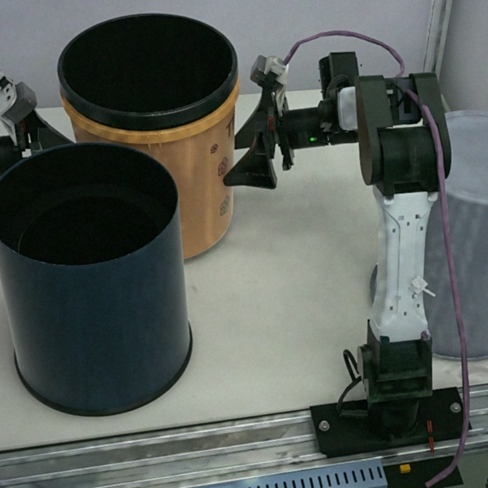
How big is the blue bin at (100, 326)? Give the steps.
True size ≈ 35.2 cm
Edges: (70, 143), (121, 413)
Apparent size = √((121 − 70)² + (413 − 143)²) = 275 px
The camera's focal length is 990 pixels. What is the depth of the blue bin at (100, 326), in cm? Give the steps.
Depth = focal length × true size ÷ apparent size = 990 × 35.2 ÷ 275 = 126.7 cm
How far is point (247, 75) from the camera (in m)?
1.84
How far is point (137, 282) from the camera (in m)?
1.15
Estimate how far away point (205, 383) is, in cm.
132.8
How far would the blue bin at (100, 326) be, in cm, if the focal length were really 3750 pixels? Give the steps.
Depth = focal length × true size ÷ apparent size = 3750 × 35.2 ÷ 275 = 480.0 cm
